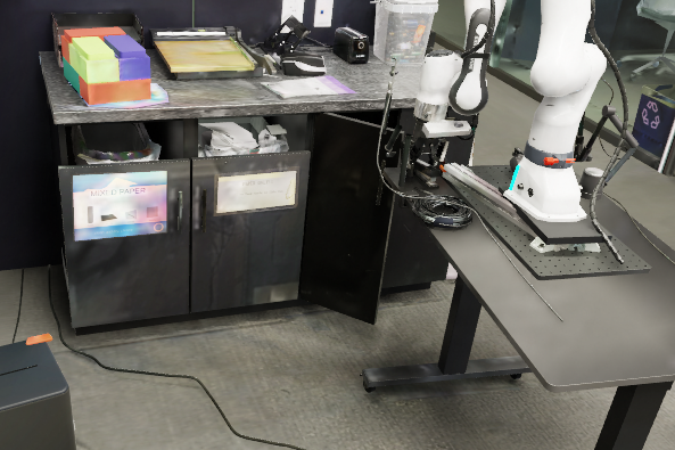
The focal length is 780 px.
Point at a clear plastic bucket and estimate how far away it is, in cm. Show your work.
Location: (389, 14)
Edge pixels: (374, 33), (429, 33)
Span in the image = 429 - 374 = 55 px
Real span ≈ 21.6 cm
Distance = focal length · real span / span in the image = 780 · 21.6 / 55 = 306.3 cm
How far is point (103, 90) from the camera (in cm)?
230.4
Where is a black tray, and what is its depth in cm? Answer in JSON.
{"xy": [105, 19], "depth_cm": 274.1}
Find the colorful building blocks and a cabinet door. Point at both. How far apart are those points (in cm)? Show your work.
Colorful building blocks: at (98, 96), depth ≈ 230.6 cm
Cabinet door: at (123, 201), depth ≈ 246.5 cm
Gap in the image plane ≈ 29.6 cm
Depth gap = 246.5 - 230.6 = 15.9 cm
Straight-line distance = √(gap in the image plane² + depth gap²) = √(29.6² + 15.9²) = 33.6 cm
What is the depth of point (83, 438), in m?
2.345
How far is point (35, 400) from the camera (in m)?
1.689
